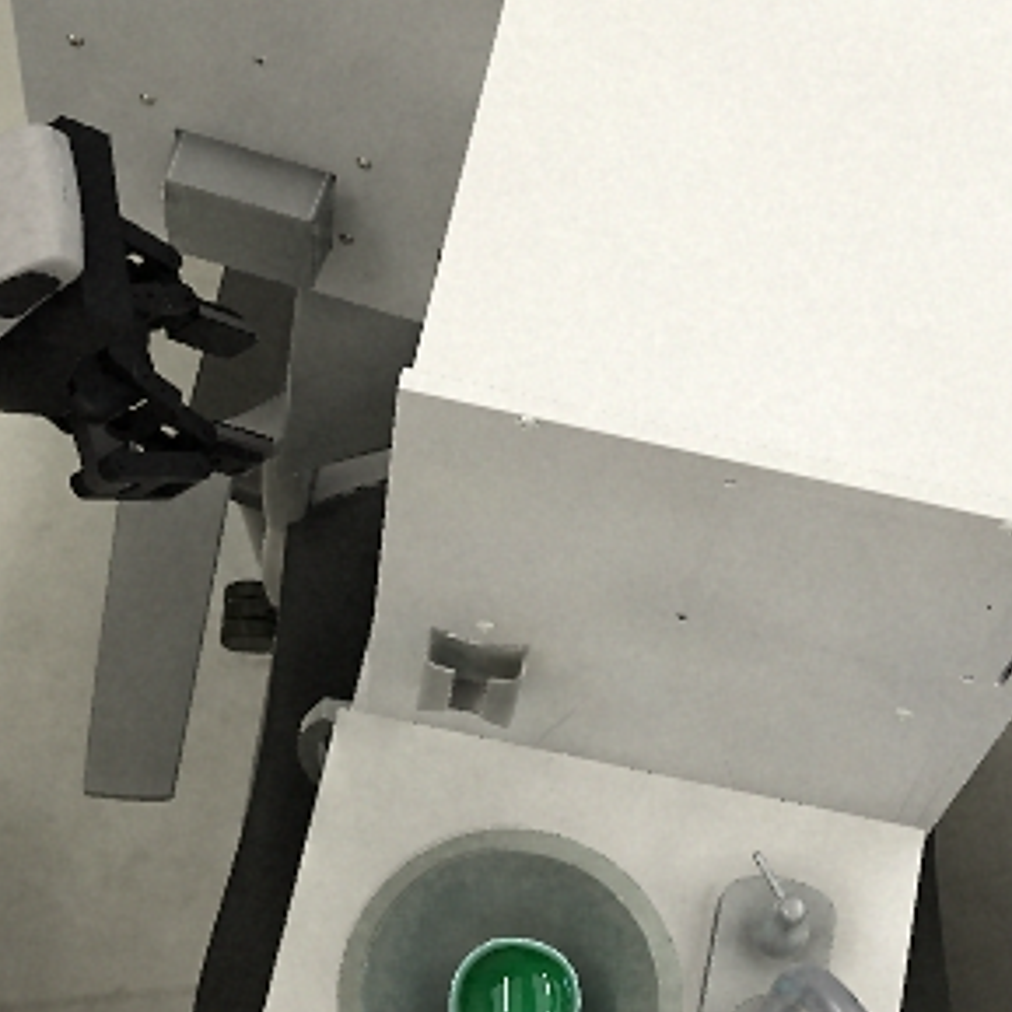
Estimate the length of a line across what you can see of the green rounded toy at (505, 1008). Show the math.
Physical size ≈ 6.1 cm
Opposite edges: (451, 1008), (576, 1008)
Size in the image = 576 - 451 = 125 px
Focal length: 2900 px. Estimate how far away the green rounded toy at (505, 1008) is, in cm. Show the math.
Distance from the camera = focal length · physical size / size in the image = 2900 · 6.1 / 125 = 141.5 cm
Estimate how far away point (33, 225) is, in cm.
110.3
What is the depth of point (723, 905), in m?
1.412
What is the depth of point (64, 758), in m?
2.297
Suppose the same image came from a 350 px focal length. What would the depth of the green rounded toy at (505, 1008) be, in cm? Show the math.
Distance from the camera = focal length · physical size / size in the image = 350 · 6.1 / 125 = 17.1 cm
